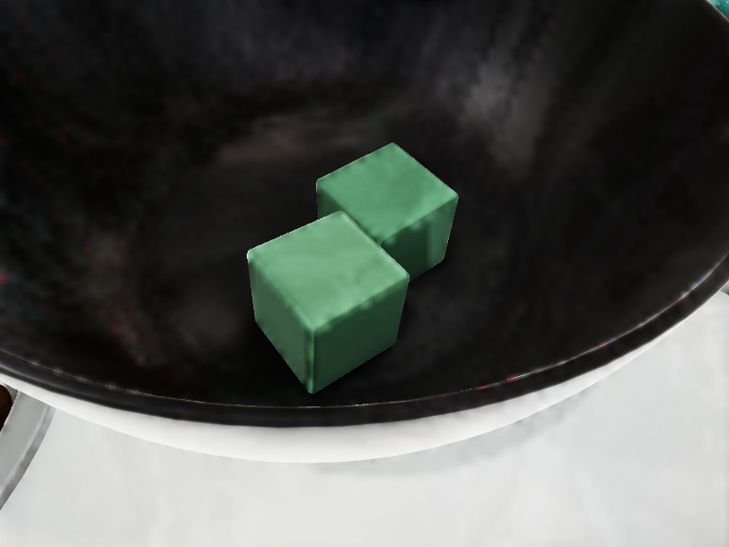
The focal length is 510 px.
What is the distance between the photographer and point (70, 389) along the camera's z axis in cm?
5.1

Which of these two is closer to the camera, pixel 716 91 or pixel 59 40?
pixel 716 91

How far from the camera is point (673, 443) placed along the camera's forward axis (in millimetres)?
147

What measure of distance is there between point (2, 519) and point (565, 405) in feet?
0.509

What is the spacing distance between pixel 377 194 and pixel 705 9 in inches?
3.20

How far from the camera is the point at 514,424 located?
0.148 m

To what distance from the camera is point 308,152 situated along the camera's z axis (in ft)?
0.554

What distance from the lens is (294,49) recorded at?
179 millimetres

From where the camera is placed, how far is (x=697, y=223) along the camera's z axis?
9.4 cm

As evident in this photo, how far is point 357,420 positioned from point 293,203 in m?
0.111

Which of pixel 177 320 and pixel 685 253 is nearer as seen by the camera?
pixel 685 253

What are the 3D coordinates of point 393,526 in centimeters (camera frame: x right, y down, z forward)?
(0.7, 6.5, 13.1)

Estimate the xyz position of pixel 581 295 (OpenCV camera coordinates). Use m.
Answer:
(0.049, 0.005, 0.116)

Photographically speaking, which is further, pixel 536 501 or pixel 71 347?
pixel 536 501

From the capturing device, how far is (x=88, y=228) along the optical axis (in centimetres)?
13.4

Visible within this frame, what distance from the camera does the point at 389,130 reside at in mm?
178

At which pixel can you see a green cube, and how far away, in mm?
(406, 200), 120 mm

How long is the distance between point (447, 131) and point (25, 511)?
165 mm
